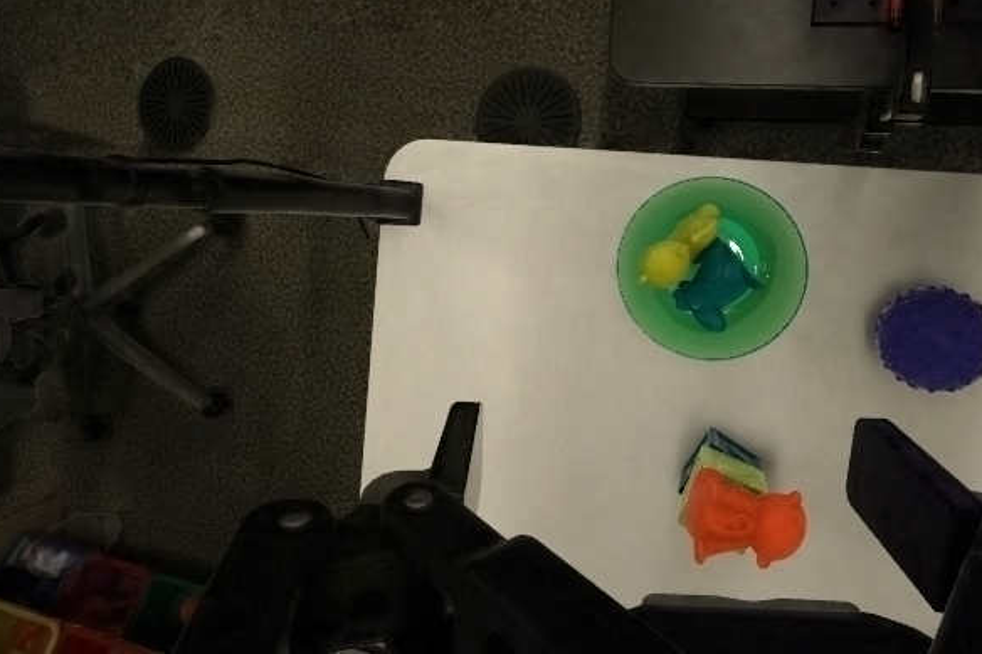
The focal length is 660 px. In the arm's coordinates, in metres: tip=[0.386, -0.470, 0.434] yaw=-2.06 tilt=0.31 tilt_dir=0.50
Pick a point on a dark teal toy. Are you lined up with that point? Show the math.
Dark teal toy: at (696, 296)
Going straight down, the gripper lands at: (696, 282)
Error right in the image ~ 0.001 m
Error up in the image ~ -0.012 m
Image right, in the arm's axes = (cos(yaw), sin(yaw)) = (cos(-2.06), sin(-2.06)) = (-0.470, -0.883)
Image up, in the arm's axes = (-sin(yaw), cos(yaw)) = (0.883, -0.470)
Move = error right * image right + error up * image up = 0.001 * (-0.470, -0.883) + (-0.012) * (0.883, -0.470) = (-0.011, 0.005) m
Target = tip + move = (0.386, -0.470) + (-0.011, 0.005) = (0.375, -0.465) m
Distance to move = sqrt((-0.011)**2 + 0.005**2) = 0.012 m
Lined up (within 0.02 m)? 0.012 < 0.02, so yes
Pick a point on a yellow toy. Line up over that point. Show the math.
Yellow toy: at (693, 229)
Going straight down, the gripper lands at: (696, 282)
Error right in the image ~ -0.005 m
Error up in the image ~ 0.047 m
Image right, in the arm's axes = (cos(yaw), sin(yaw)) = (cos(-2.06), sin(-2.06)) = (-0.470, -0.883)
Image up, in the arm's axes = (-sin(yaw), cos(yaw)) = (0.883, -0.470)
Move = error right * image right + error up * image up = -0.005 * (-0.470, -0.883) + 0.047 * (0.883, -0.470) = (0.044, -0.018) m
Target = tip + move = (0.386, -0.470) + (0.044, -0.018) = (0.430, -0.488) m
Distance to move = sqrt(0.044**2 + (-0.018)**2) = 0.048 m
Lined up already (within 0.02 m)? 0.048 >= 0.02, so no
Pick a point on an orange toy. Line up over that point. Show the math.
Orange toy: at (718, 510)
Going straight down, the gripper lands at: (696, 282)
Error right in the image ~ 0.025 m
Error up in the image ~ -0.155 m
Image right, in the arm's axes = (cos(yaw), sin(yaw)) = (cos(-2.06), sin(-2.06)) = (-0.470, -0.883)
Image up, in the arm's axes = (-sin(yaw), cos(yaw)) = (0.883, -0.470)
Move = error right * image right + error up * image up = 0.025 * (-0.470, -0.883) + (-0.155) * (0.883, -0.470) = (-0.149, 0.051) m
Target = tip + move = (0.386, -0.470) + (-0.149, 0.051) = (0.237, -0.419) m
Distance to move = sqrt((-0.149)**2 + 0.051**2) = 0.157 m
Lined up already (within 0.02 m)? 0.157 >= 0.02, so no
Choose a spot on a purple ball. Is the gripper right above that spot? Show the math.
Purple ball: at (918, 347)
Going straight down, the gripper lands at: (696, 282)
Error right in the image ~ 0.166 m
Error up in the image ~ -0.036 m
Image right, in the arm's axes = (cos(yaw), sin(yaw)) = (cos(-2.06), sin(-2.06)) = (-0.470, -0.883)
Image up, in the arm's axes = (-sin(yaw), cos(yaw)) = (0.883, -0.470)
Move = error right * image right + error up * image up = 0.166 * (-0.470, -0.883) + (-0.036) * (0.883, -0.470) = (-0.110, -0.130) m
Target = tip + move = (0.386, -0.470) + (-0.110, -0.130) = (0.276, -0.600) m
Distance to move = sqrt((-0.110)**2 + (-0.130)**2) = 0.170 m
Lined up (within 0.02 m)? 0.170 >= 0.02, so no
